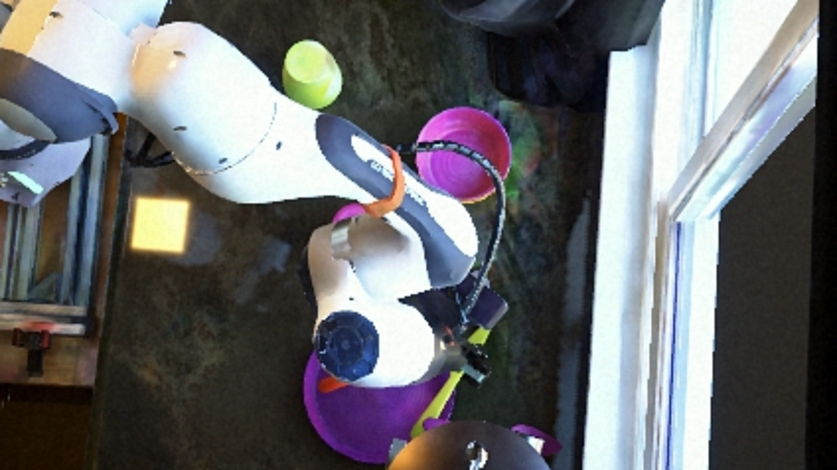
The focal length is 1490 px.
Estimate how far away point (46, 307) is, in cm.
187.0
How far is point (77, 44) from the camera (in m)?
1.256
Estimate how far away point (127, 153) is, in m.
1.418
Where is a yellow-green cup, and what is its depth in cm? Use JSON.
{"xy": [316, 81], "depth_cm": 184.6}
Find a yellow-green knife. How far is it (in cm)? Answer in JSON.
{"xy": [441, 401], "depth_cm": 182.5}
